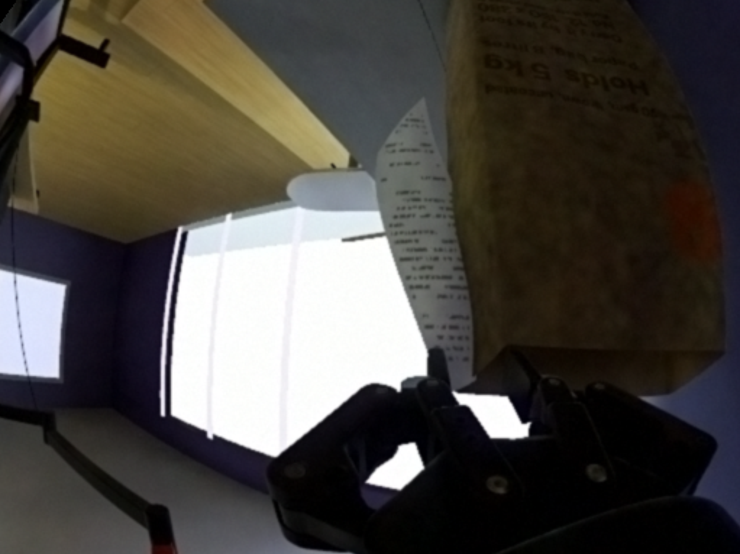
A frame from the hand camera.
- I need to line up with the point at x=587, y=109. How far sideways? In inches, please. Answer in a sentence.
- Seen from the wrist camera, the point at x=587, y=109 is offset from the fingertips by 2.7 in right.
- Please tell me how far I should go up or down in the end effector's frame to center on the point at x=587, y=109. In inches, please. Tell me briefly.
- Move the gripper 5.5 in up.
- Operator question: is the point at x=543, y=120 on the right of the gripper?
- Yes.
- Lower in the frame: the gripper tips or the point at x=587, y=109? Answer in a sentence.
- In the frame, the gripper tips appear lower than the point at x=587, y=109.
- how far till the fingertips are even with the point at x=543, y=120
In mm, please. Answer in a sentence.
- Along the tool axis, the point at x=543, y=120 sits beyond the tool tip by 16 mm.
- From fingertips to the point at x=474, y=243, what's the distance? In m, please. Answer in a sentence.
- The straight-line distance between the gripper tips and the point at x=474, y=243 is 0.063 m.
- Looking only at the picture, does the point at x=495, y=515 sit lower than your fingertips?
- Yes.
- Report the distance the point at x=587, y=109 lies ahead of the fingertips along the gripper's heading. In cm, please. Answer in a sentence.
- The point at x=587, y=109 lies ahead of the gripper tips, along the gripper axis, by 2.0 cm.
